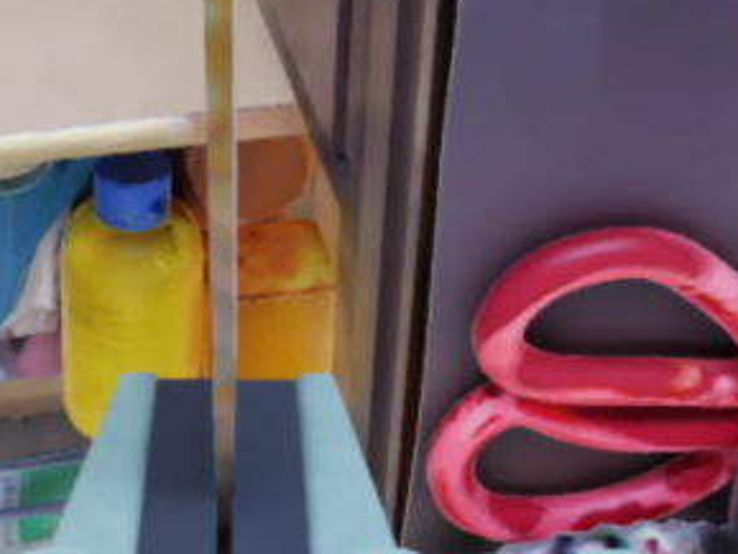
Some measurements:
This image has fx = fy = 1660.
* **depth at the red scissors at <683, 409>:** 38.1 cm
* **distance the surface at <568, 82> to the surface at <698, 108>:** 3.0 cm
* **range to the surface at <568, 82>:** 32.2 cm
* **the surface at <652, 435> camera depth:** 37.6 cm
